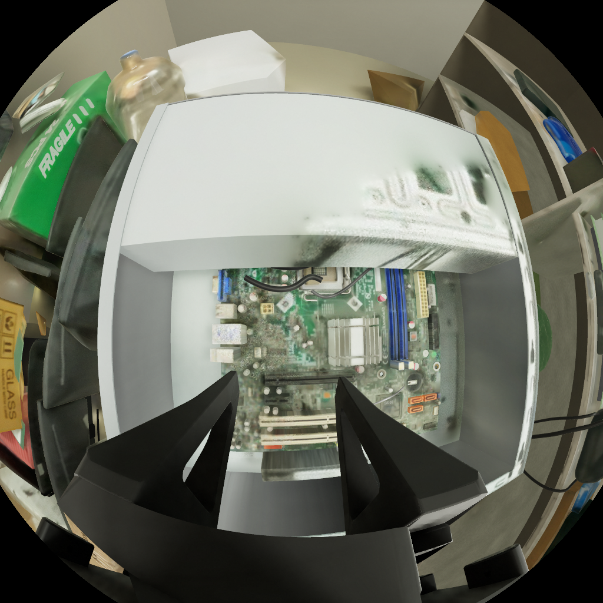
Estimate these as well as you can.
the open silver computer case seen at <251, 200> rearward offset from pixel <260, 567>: 117 mm.
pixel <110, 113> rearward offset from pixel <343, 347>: 168 mm.
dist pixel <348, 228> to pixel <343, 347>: 112 mm.
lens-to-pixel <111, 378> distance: 113 mm.
